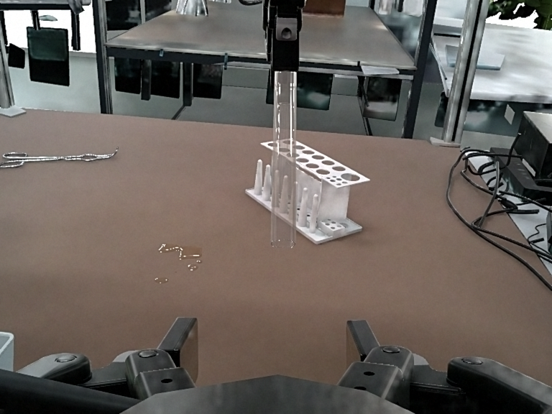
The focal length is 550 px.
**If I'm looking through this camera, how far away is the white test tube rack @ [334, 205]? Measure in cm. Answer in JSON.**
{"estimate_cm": 93.1}

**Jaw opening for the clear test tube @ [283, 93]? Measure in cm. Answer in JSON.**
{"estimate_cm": 1.8}

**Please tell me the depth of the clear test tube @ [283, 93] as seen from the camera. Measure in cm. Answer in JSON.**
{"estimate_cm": 42.8}

